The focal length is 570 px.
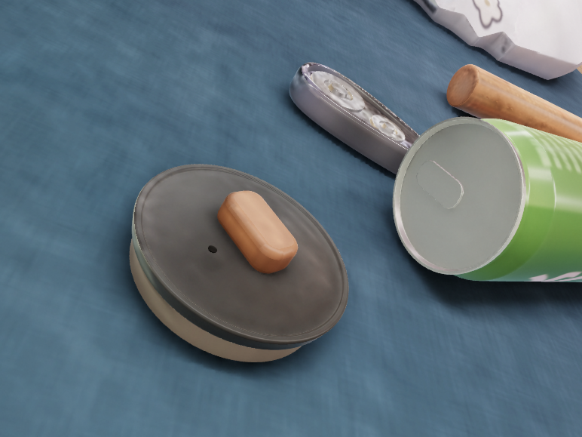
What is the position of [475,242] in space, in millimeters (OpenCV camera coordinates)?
(58, 8, 178)

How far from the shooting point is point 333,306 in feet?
0.461

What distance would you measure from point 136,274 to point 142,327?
0.042 ft

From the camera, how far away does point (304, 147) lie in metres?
0.220

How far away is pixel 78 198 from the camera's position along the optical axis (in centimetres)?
14.3

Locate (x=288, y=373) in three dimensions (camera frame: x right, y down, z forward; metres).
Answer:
(-0.001, 0.037, 0.135)

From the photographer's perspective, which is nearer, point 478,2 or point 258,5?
point 258,5

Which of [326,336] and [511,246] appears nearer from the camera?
[326,336]

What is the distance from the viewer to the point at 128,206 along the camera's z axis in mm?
149

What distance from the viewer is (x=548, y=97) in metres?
0.507

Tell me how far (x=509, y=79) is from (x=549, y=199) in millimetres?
349

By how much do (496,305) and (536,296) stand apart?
0.101 feet

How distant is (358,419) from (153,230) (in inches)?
2.61

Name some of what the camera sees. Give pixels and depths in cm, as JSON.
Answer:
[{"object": "green can", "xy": [488, 225], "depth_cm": 17.5}, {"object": "kettle lid", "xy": [202, 241], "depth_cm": 13.2}]

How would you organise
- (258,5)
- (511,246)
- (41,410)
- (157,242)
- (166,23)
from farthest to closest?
(258,5)
(166,23)
(511,246)
(157,242)
(41,410)

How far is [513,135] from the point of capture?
175 mm

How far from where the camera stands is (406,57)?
0.378m

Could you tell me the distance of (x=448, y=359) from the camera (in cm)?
16.9
